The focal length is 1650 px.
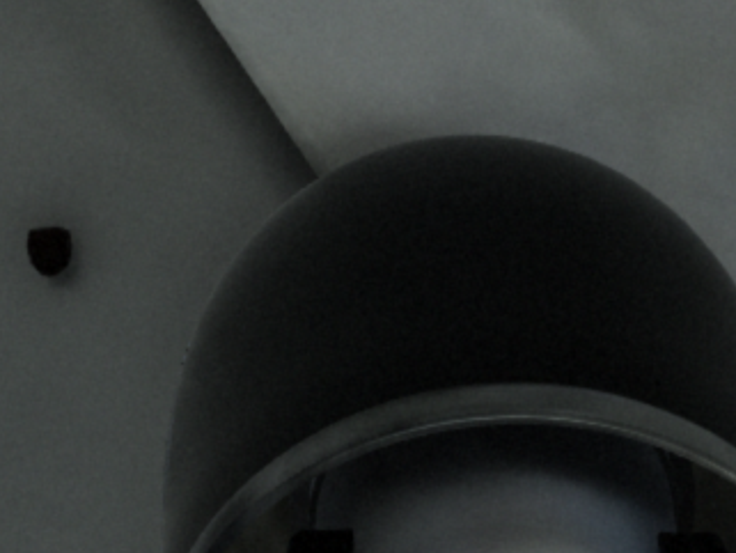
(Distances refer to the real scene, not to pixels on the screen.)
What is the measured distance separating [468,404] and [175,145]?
0.121 m

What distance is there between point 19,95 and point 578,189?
4.01 inches

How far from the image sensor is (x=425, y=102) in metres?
0.251

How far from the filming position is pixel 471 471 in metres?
0.182

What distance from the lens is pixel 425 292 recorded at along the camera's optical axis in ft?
0.622

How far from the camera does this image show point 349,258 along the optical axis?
20.4 cm

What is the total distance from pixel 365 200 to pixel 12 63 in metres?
0.081

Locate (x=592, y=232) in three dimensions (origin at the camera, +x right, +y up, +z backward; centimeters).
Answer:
(2.8, 0.5, -20.6)

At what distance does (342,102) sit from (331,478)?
0.069 metres

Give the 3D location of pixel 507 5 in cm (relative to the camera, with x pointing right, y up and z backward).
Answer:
(2.2, 4.2, -25.2)

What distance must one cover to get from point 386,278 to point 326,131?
5.8cm

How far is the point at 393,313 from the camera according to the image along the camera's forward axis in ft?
0.614

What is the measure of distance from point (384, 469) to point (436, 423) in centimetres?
2.7

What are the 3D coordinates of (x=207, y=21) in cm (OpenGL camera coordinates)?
(-2.6, 4.1, -26.6)

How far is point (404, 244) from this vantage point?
202 millimetres

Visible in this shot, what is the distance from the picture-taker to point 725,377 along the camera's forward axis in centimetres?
18.8

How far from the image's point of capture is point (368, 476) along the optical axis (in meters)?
0.191

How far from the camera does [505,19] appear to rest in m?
0.252
